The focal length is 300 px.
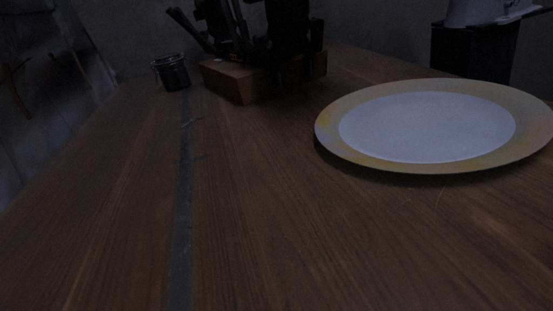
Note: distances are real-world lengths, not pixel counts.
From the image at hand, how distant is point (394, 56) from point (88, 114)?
119.4 cm

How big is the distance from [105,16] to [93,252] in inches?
39.31

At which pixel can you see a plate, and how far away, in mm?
[348,129], 409 mm

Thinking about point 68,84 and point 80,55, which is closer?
point 68,84

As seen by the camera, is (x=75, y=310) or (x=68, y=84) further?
(x=68, y=84)

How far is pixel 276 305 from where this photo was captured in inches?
8.34

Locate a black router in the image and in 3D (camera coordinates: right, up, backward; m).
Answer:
(233,50), at (-0.097, 0.234, -0.661)

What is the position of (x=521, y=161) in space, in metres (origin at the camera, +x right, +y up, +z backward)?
(0.238, -0.006, -0.288)

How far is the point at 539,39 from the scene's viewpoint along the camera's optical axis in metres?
1.439

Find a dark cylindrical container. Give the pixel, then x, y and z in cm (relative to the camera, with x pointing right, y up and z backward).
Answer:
[176, 78], at (-26.7, 20.6, -79.3)

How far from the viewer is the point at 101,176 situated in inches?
17.82

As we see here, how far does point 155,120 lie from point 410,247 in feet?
1.841

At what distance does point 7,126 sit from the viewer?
49.0cm

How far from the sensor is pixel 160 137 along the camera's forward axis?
54.0 cm

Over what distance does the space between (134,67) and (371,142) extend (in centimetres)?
102.7

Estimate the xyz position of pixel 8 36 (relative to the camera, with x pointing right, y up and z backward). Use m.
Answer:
(-0.507, 0.225, -0.561)

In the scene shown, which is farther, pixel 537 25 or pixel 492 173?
pixel 537 25

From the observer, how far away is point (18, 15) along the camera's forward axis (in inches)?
24.45

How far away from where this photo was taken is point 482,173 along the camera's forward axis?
28.4cm

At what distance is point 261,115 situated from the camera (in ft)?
1.740
